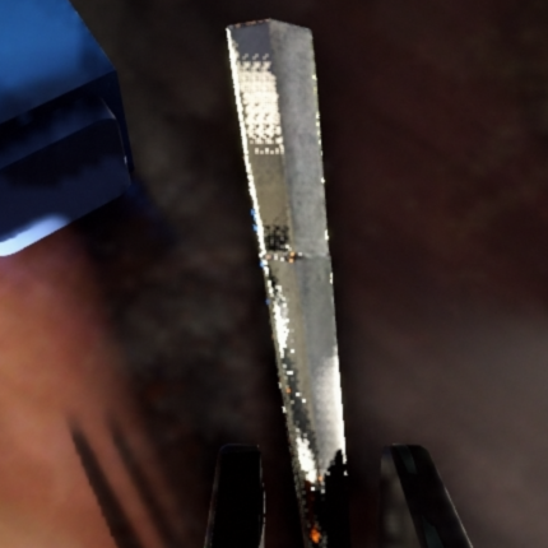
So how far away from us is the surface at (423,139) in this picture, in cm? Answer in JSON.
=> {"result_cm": 12}
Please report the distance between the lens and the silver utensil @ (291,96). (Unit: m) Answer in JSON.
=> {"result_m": 0.11}
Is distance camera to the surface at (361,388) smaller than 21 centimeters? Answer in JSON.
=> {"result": true}
